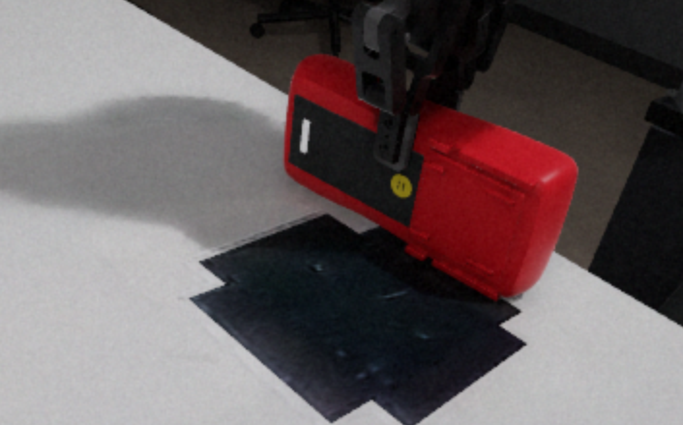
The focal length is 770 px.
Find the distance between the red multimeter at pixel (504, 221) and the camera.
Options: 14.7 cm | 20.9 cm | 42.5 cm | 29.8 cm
42.5 cm
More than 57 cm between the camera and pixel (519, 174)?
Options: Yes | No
No
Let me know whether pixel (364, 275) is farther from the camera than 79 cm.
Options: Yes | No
No
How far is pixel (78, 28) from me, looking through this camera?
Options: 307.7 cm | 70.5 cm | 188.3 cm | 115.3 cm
70.5 cm
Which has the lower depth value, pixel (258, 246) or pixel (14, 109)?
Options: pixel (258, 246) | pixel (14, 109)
pixel (258, 246)
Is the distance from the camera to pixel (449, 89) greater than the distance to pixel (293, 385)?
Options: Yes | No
Yes
